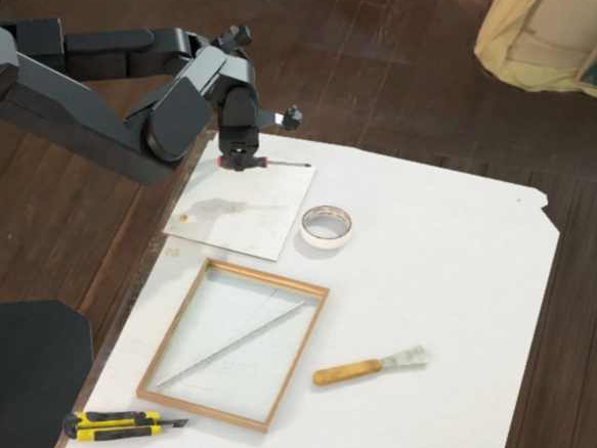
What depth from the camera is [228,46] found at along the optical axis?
10.788ft

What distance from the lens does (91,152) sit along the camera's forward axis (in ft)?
9.243

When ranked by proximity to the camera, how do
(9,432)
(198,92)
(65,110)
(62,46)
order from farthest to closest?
(9,432), (62,46), (198,92), (65,110)

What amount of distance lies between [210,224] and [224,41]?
353mm

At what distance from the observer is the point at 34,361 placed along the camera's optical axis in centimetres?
358.4

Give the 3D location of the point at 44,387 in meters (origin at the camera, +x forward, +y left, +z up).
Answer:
(3.538, 0.474, -0.305)

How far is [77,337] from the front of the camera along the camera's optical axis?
3637 millimetres

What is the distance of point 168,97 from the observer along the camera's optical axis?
114.20 inches

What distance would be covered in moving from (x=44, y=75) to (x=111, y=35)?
20.41 inches

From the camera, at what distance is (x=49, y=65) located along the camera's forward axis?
10.490 ft

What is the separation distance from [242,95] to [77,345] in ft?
2.499

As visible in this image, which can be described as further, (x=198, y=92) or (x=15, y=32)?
(x=15, y=32)

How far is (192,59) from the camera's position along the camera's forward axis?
3.064 m

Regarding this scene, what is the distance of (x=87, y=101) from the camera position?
2.781m

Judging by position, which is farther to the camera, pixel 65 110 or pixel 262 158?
pixel 262 158

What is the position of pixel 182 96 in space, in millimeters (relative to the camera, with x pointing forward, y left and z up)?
(2929, 179, 197)

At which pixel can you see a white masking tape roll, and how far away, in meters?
(331, 243), 3.172 meters

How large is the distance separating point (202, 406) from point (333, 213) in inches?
19.77
